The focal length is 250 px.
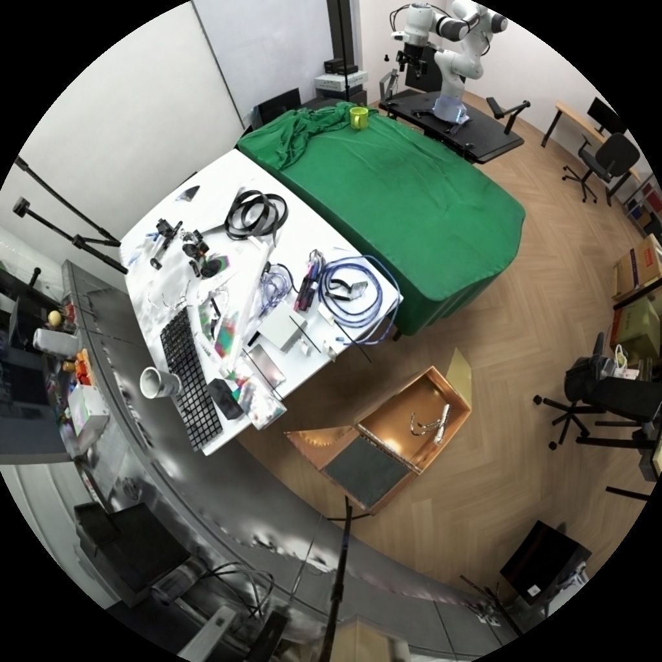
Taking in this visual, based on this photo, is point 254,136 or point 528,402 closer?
point 254,136

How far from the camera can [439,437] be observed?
0.771m

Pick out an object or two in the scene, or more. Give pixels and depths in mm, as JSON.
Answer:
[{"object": "blue cable", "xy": [378, 285], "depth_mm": 718}, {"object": "purple cable", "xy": [262, 291], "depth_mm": 747}, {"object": "black computer keyboard", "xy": [176, 353], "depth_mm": 705}, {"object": "black coiled strip", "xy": [241, 198], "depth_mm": 812}]

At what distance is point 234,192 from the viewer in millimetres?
850

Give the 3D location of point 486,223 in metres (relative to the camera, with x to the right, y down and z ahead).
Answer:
(0.553, -0.383, 0.703)

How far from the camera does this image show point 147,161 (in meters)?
1.100

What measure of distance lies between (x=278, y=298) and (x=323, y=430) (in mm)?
465

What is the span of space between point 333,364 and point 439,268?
85.8 cm

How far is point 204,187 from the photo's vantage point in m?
0.936

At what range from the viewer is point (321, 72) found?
1449 millimetres

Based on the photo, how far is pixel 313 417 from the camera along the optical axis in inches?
52.08

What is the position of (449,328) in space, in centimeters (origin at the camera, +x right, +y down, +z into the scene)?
(71.5, -1.8, 137.7)

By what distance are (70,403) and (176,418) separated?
543mm

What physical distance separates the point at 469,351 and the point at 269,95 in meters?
2.516

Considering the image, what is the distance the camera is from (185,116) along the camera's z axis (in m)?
1.050

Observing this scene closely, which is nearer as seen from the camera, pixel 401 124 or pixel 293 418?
pixel 401 124

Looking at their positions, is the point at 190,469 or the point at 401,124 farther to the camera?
the point at 401,124

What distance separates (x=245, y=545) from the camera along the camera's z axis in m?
0.601
